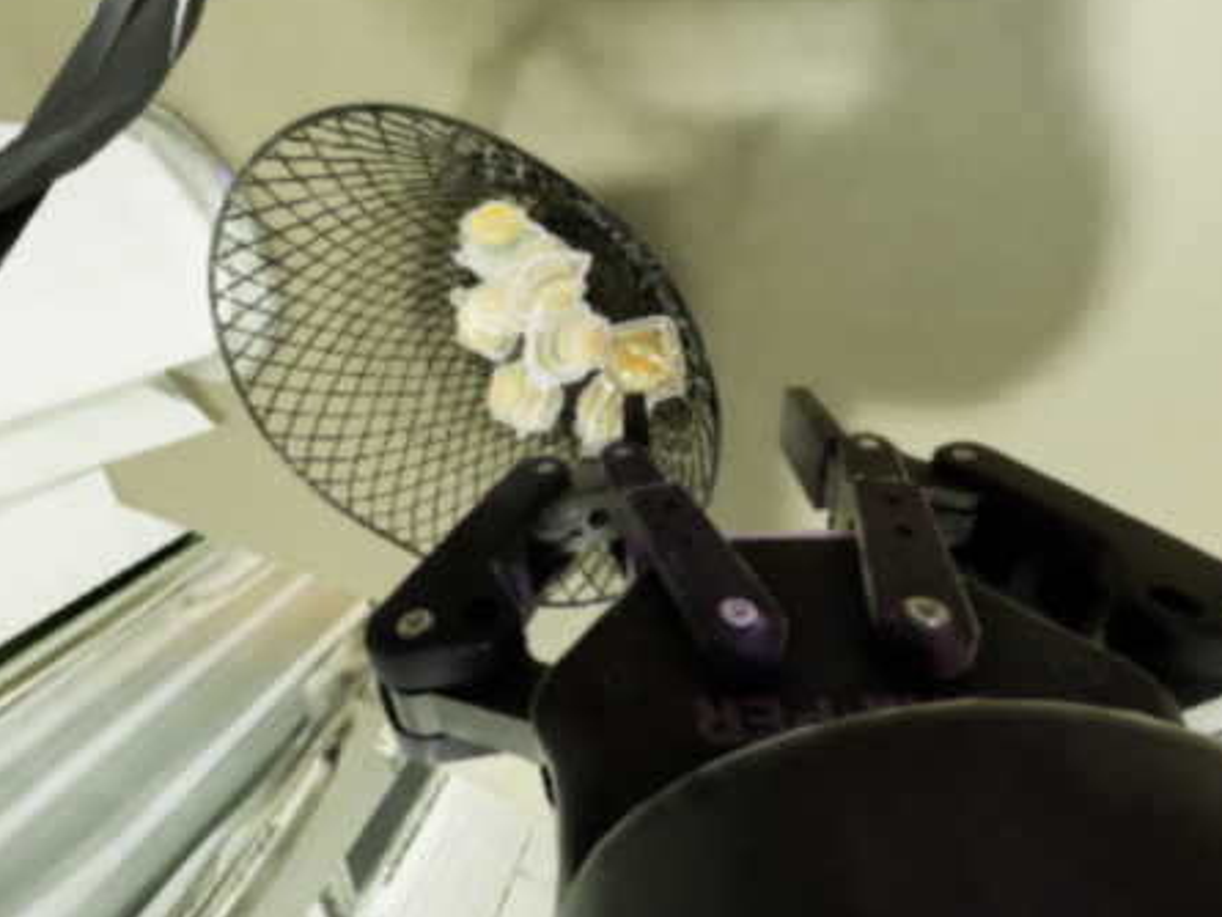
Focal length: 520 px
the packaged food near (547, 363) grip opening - 1.4 inches
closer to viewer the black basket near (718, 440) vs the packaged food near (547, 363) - The black basket
